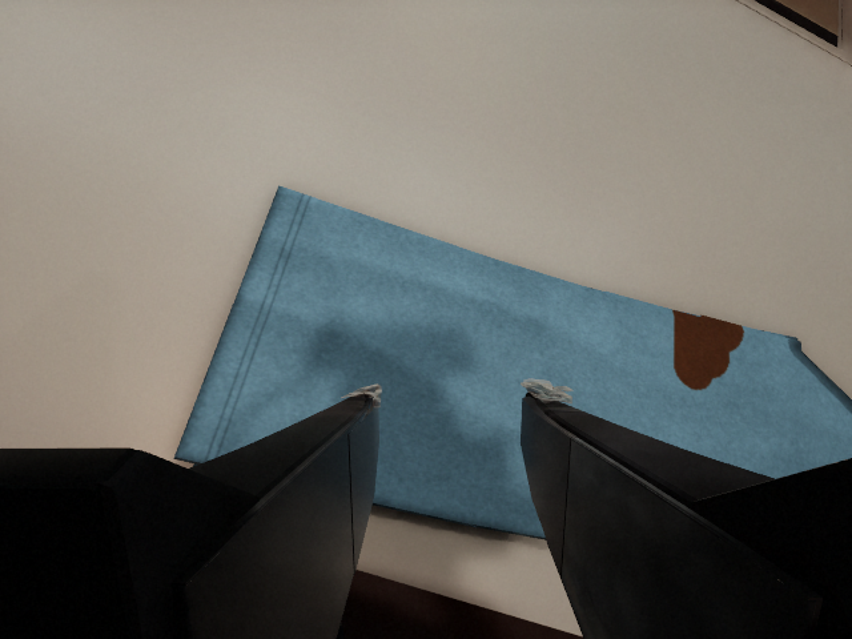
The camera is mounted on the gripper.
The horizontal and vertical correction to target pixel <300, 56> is 88 mm left and 133 mm up.
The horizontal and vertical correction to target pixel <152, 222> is 156 mm left and 32 mm up.
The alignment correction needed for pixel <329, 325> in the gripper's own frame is 59 mm left and 23 mm down.
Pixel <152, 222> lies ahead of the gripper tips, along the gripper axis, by 172 mm.
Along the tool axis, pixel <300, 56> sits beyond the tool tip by 252 mm.
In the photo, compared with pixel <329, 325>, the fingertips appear lower.
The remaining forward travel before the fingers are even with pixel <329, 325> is 159 mm.
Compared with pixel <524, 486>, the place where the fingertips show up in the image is higher.
